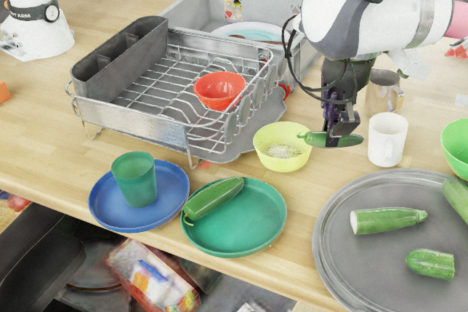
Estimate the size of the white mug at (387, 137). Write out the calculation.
True size ≈ 10.6 cm
Edges: (386, 167), (389, 112)
Apparent size = sqrt((389 - 386)^2 + (167 - 112)^2) = 55 px
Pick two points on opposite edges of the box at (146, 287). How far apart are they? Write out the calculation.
True size ≈ 12.8 cm
Edges: (135, 299), (168, 266)
Apparent size = sqrt((168 - 135)^2 + (299 - 266)^2) = 47 px
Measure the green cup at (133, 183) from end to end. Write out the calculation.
True size ≈ 10.3 cm
Edges: (131, 151), (136, 207)
Apparent size = sqrt((136 - 131)^2 + (207 - 151)^2) = 56 px
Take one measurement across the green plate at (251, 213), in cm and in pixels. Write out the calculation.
True size ≈ 18.5 cm
Edges: (193, 245), (282, 197)
Apparent size = sqrt((282 - 193)^2 + (245 - 197)^2) = 101 px
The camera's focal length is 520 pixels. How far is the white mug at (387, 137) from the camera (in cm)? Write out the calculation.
Distance from the camera = focal length * true size / apparent size = 520 * 10.6 / 55 = 100.2 cm
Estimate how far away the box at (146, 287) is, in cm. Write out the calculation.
Distance from the camera = focal length * true size / apparent size = 520 * 12.8 / 47 = 141.6 cm
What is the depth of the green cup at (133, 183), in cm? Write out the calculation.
Distance from the camera = focal length * true size / apparent size = 520 * 10.3 / 56 = 95.6 cm
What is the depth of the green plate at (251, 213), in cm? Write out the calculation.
Distance from the camera = focal length * true size / apparent size = 520 * 18.5 / 101 = 95.2 cm
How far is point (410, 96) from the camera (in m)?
1.206
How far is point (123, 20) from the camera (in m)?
1.592
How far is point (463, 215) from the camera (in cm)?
88.0
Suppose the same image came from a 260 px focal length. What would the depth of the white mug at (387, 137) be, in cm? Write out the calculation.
Distance from the camera = focal length * true size / apparent size = 260 * 10.6 / 55 = 50.1 cm
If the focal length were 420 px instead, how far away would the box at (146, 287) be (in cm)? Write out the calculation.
Distance from the camera = focal length * true size / apparent size = 420 * 12.8 / 47 = 114.4 cm
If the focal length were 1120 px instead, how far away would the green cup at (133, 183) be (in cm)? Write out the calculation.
Distance from the camera = focal length * true size / apparent size = 1120 * 10.3 / 56 = 206.0 cm
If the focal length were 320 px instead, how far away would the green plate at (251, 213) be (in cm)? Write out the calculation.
Distance from the camera = focal length * true size / apparent size = 320 * 18.5 / 101 = 58.6 cm
